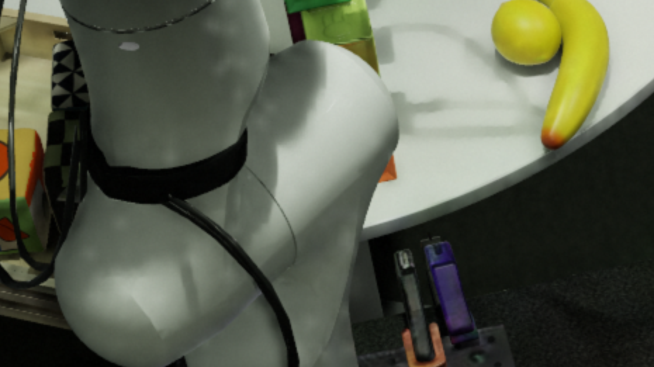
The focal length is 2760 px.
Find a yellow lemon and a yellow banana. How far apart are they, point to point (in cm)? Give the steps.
Yellow lemon: pixel (535, 37), depth: about 228.8 cm
Yellow banana: pixel (578, 45), depth: about 228.1 cm
Difference in the image plane: about 3.6 cm
Depth difference = 228.8 - 228.1 = 0.7 cm
Straight-line distance = sqrt(difference in the image plane^2 + depth difference^2) = sqrt(3.6^2 + 0.7^2) = 3.7 cm
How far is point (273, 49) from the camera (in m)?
2.383
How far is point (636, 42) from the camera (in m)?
2.324
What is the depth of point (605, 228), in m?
3.164
